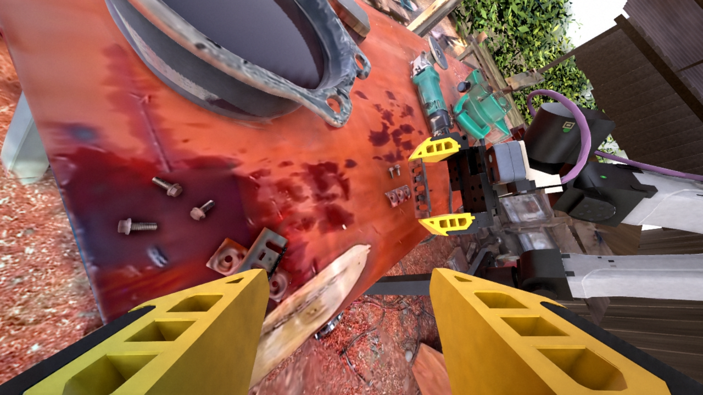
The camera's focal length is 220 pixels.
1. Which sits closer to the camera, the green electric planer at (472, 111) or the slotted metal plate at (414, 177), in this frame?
The slotted metal plate
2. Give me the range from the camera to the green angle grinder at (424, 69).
613 mm
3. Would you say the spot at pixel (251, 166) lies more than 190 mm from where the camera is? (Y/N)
Y
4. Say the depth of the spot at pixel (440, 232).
290 mm
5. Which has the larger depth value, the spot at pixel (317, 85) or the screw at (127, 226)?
The spot at pixel (317, 85)
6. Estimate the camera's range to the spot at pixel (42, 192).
638 mm
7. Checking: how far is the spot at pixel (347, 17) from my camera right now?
437 mm
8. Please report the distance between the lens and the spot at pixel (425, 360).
1282 mm
